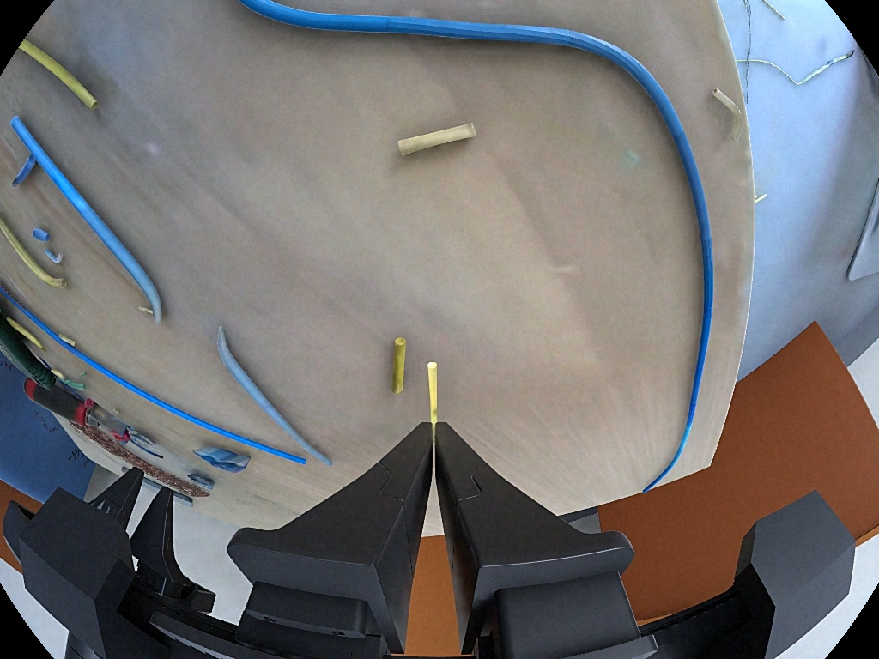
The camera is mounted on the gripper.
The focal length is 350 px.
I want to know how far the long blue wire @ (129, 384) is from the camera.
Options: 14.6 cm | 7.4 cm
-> 14.6 cm
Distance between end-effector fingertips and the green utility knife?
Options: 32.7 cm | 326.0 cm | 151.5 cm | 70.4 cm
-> 32.7 cm
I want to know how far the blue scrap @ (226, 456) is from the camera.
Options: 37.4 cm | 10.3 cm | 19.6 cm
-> 19.6 cm
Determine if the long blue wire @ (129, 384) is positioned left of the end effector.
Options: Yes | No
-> Yes
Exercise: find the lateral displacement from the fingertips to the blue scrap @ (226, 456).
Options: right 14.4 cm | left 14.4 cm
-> left 14.4 cm
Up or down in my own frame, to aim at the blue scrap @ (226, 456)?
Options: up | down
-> down
